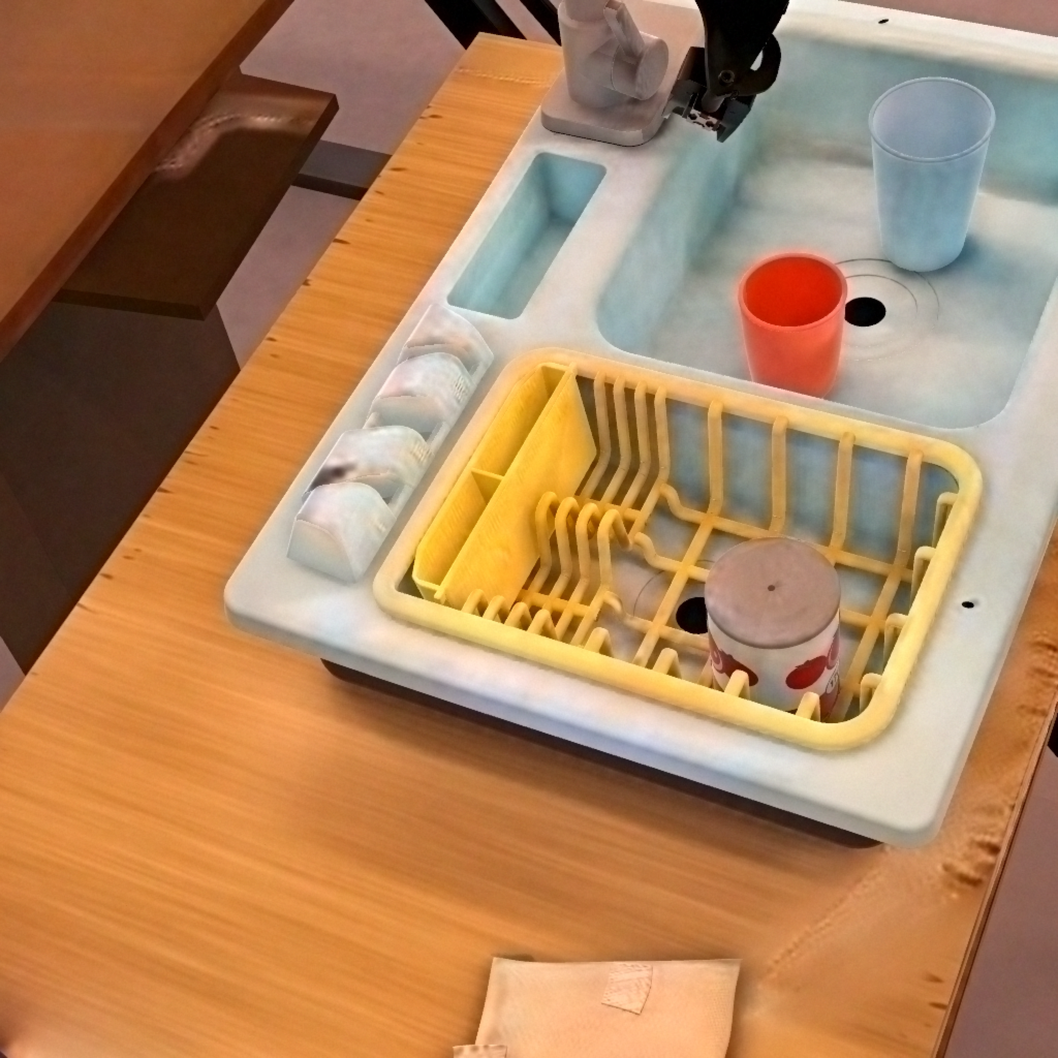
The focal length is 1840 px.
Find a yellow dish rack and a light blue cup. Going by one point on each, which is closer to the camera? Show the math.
Yellow dish rack: pixel (498, 474), depth ≈ 69.3 cm
Light blue cup: pixel (910, 134), depth ≈ 78.5 cm
Compare the depths: 69.3 < 78.5
Closer to the camera: yellow dish rack
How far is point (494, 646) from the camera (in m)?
0.631
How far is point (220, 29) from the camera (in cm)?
87.8
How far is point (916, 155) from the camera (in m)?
0.793
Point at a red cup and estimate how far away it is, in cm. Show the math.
Position in the image: (794, 283)
Edges: (740, 318), (842, 328)
Span in pixels = √((842 - 740)² + (328 - 318)²) = 102 px
True span ≈ 4.1 cm
Depth = focal length · true span / span in pixels = 1840 · 4.1 / 102 = 74.0 cm
